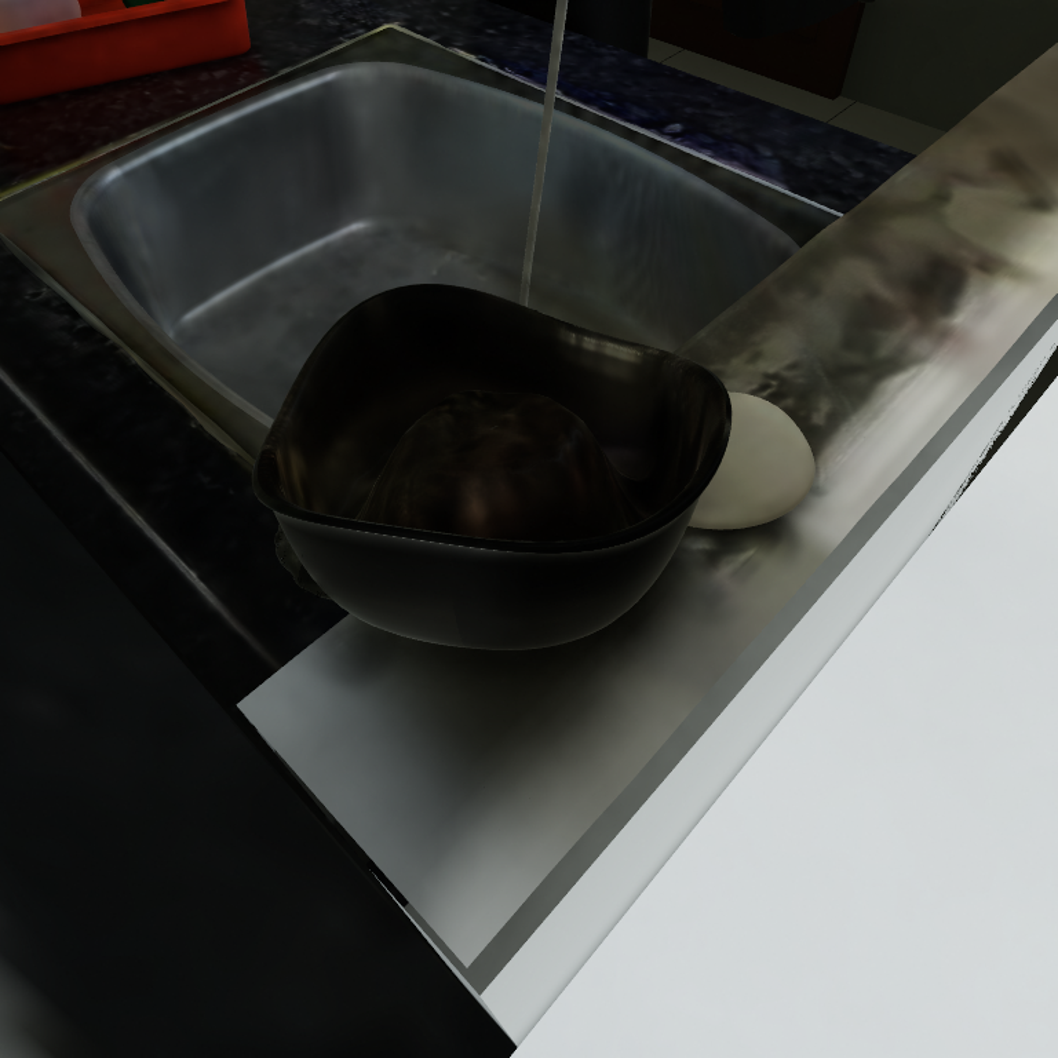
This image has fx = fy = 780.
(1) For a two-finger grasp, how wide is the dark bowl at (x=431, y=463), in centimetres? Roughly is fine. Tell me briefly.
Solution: Measured across, the dark bowl at (x=431, y=463) comes to 10 cm.
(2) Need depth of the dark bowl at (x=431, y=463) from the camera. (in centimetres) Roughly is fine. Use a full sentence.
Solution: The camera's distance to the dark bowl at (x=431, y=463) comes out to 18 cm.
